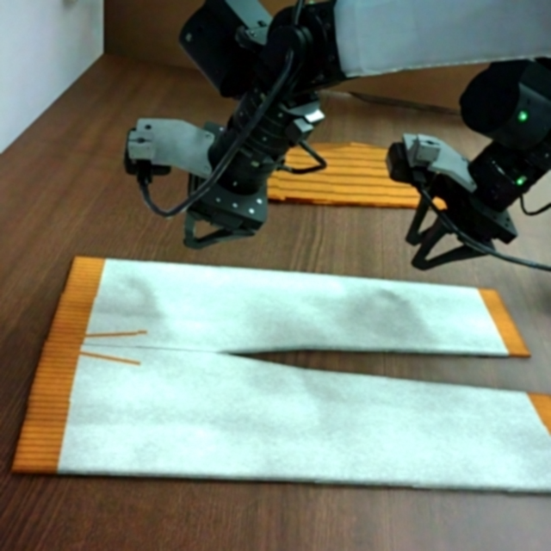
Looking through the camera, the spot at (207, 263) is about 84.5 cm away.
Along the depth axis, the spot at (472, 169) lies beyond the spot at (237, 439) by 13.8 cm.
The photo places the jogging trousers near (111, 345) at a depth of 69.3 cm.
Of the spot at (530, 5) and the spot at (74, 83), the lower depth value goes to the spot at (530, 5).
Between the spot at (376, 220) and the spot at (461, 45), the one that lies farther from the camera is the spot at (376, 220).
